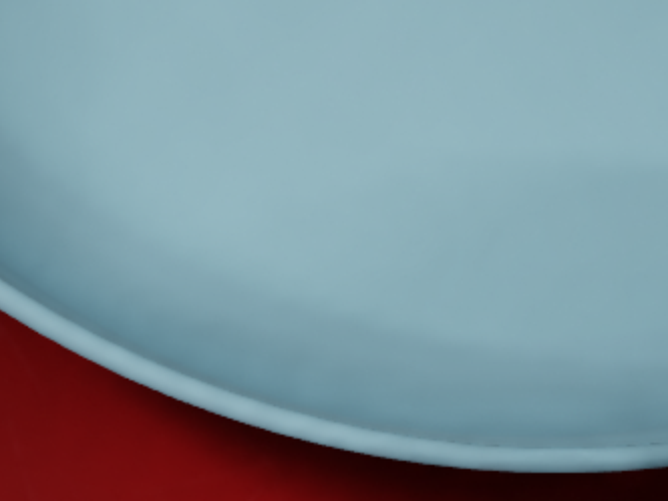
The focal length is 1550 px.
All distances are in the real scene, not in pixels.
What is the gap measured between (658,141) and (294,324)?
4.7 cm

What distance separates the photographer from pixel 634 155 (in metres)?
0.174

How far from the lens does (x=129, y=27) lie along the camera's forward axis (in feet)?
0.568

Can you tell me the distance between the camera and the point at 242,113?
0.171 meters

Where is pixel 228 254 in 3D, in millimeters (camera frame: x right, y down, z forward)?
(-11, 0, 165)

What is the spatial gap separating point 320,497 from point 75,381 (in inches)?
1.10

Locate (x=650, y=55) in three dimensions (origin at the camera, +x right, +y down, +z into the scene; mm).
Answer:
(37, -23, 179)

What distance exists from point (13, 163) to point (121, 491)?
36 mm

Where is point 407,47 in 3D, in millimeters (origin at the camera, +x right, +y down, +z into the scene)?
(8, -23, 176)

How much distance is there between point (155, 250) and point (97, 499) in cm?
2.6

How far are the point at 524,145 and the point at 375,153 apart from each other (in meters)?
0.017

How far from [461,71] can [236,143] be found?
2.7 centimetres

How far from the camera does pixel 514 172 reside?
0.563ft

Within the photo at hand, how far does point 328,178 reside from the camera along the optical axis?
0.169 m

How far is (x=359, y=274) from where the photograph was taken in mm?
165

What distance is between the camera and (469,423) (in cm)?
15.7

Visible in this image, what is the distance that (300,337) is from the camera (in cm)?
16.2

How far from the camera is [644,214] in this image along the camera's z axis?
0.171m
